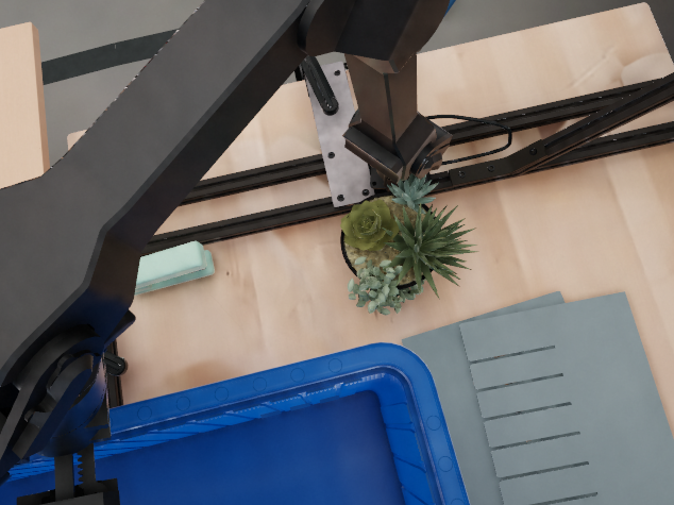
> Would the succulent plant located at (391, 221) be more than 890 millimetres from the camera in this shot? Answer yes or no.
no
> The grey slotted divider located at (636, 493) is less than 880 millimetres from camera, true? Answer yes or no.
yes
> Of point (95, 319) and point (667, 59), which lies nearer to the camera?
point (95, 319)
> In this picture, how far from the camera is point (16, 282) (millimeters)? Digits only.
224
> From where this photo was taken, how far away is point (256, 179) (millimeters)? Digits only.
721
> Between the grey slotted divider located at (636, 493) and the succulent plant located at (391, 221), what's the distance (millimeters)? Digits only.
371
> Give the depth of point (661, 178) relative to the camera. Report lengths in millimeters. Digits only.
717
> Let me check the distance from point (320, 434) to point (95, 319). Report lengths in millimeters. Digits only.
449
